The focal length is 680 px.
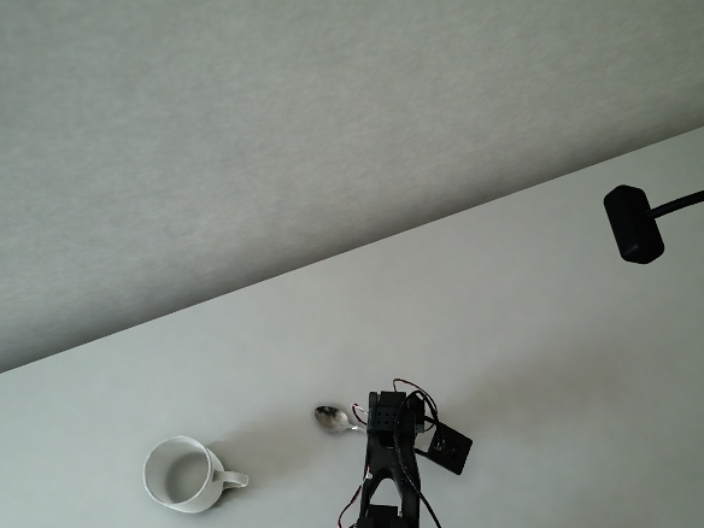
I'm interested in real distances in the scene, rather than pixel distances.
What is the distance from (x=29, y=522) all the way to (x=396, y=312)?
0.573 meters

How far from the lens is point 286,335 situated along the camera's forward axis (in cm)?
99.8

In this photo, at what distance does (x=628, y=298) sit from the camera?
99.4cm

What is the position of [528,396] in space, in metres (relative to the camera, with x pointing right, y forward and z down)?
(0.242, 0.937, 0.181)

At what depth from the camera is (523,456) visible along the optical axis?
2.954 feet

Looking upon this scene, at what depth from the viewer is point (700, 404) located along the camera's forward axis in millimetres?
918

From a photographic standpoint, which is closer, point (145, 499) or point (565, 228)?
point (145, 499)

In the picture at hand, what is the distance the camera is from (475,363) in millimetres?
962

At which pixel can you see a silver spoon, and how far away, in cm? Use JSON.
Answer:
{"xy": [339, 423], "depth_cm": 93.2}

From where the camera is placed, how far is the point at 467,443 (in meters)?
0.839

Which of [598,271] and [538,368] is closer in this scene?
[538,368]

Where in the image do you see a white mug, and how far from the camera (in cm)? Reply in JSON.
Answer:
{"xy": [183, 490], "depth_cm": 90.1}

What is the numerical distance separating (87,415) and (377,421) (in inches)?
18.16

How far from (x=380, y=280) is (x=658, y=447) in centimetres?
44.0

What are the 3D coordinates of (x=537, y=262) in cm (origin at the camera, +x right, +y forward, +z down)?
(27.8, 102.9, -0.3)

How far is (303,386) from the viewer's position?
962 millimetres

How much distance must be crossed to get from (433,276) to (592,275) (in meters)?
0.234

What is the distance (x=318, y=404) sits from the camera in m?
0.948

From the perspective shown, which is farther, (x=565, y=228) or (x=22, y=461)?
(x=565, y=228)
